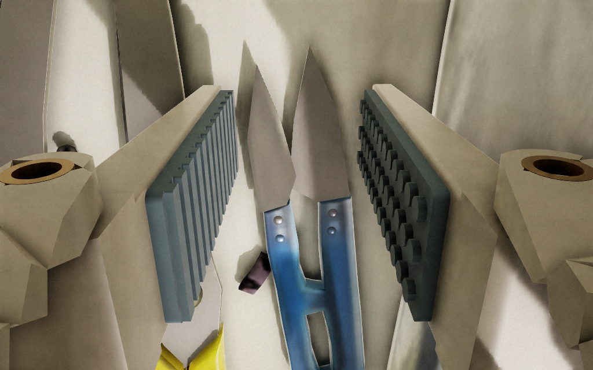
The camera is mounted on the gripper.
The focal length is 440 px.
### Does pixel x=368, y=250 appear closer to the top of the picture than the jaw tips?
No.

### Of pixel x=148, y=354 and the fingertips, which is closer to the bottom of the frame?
Pixel x=148, y=354 is closer to the bottom edge than the fingertips.

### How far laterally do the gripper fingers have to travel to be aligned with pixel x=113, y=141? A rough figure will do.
The left-right offset of pixel x=113, y=141 with respect to the end effector is 2 inches to the left.

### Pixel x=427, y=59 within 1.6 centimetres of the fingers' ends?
No.

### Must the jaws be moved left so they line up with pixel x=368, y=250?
No.

